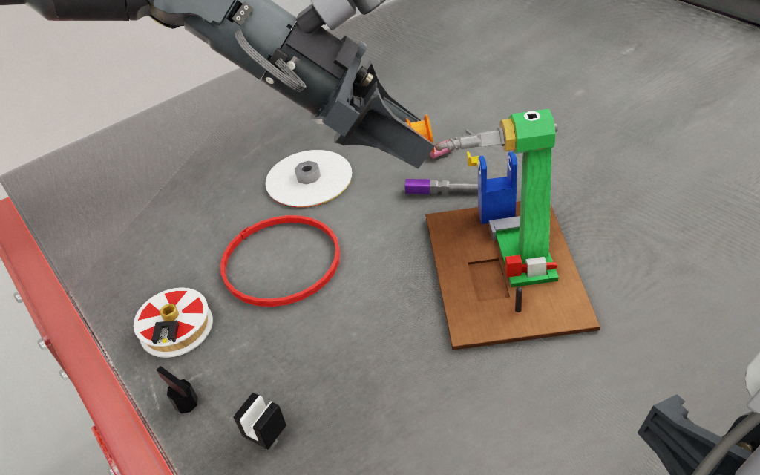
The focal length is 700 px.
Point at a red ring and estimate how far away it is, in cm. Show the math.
Position in the image: (320, 285)
Edges: (222, 278), (338, 243)
Span in pixels = √((338 − 222)² + (278 − 243)²) = 121 px
Physical span ≈ 12.5 cm
Distance from the camera = focal length × physical span / span in pixels = 700 × 12.5 / 121 = 72.3 cm
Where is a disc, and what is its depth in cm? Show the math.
Position in the image: (299, 176)
Edges: (266, 178), (351, 178)
Span in pixels = 351 − 266 = 85 px
Physical span ≈ 10.4 cm
Distance from the camera = focal length × physical span / span in pixels = 700 × 10.4 / 85 = 85.6 cm
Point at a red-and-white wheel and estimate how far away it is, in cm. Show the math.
Position in the image: (177, 334)
Edges: (139, 339), (207, 305)
Span in pixels = √((207 − 139)² + (339 − 305)²) = 76 px
Physical span ≈ 6.9 cm
Distance from the camera = focal length × physical span / span in pixels = 700 × 6.9 / 76 = 63.6 cm
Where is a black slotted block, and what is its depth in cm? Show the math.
Position in the image: (253, 415)
Edges: (239, 409), (281, 432)
Span in pixels = √((281 − 239)² + (432 − 409)²) = 48 px
Physical span ≈ 4.0 cm
Distance from the camera = focal length × physical span / span in pixels = 700 × 4.0 / 48 = 58.3 cm
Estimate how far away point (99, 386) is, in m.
0.650
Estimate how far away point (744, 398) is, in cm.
56.6
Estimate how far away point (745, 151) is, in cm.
78.6
